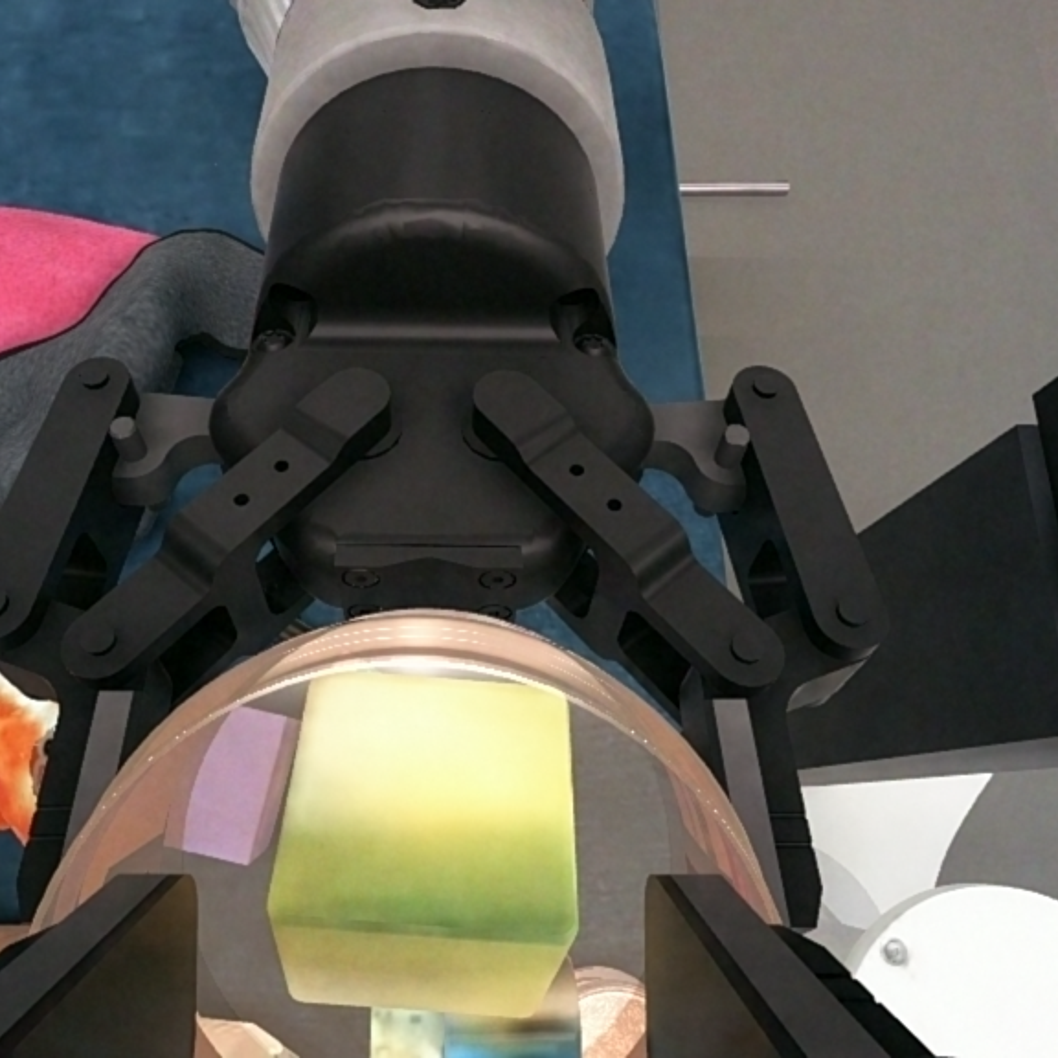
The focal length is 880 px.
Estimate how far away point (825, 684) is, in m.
0.144
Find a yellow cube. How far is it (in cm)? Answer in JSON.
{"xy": [397, 888], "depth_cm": 10.1}
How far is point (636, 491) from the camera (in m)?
0.145
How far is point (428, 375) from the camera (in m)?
0.166
